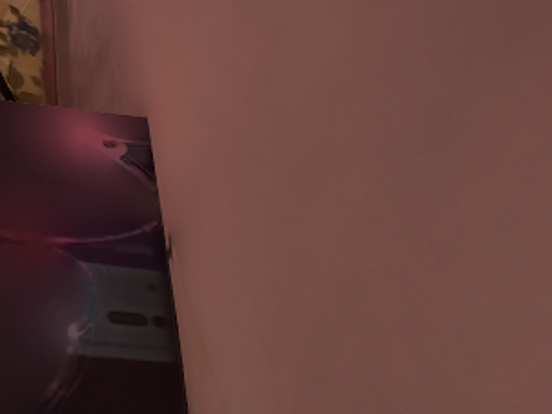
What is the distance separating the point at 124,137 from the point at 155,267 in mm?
65

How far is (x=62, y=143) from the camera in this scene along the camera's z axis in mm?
408

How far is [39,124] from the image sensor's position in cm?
40.9

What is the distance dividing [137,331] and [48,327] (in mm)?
34

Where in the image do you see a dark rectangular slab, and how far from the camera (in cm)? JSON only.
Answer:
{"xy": [53, 298], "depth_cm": 36.6}

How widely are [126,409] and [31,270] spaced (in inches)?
2.54

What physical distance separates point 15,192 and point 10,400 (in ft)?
0.29

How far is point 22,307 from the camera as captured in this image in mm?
358

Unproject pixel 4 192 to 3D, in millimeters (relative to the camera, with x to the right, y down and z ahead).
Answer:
(-107, -6, 384)

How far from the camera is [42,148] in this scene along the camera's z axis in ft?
1.32

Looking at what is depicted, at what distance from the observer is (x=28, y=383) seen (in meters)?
0.34

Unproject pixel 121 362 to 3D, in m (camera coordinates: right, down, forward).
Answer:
(-0.058, 0.057, 0.361)

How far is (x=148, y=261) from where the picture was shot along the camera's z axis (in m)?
0.39

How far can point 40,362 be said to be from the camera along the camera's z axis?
34.9 centimetres

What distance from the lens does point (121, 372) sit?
35.9cm
